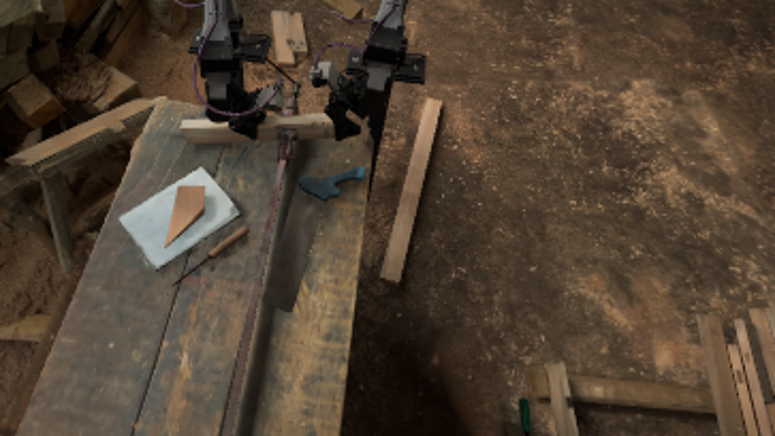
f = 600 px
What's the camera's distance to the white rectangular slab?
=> about 4.6 ft
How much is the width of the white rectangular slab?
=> about 0.8 ft
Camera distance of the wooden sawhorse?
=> about 5.8 ft
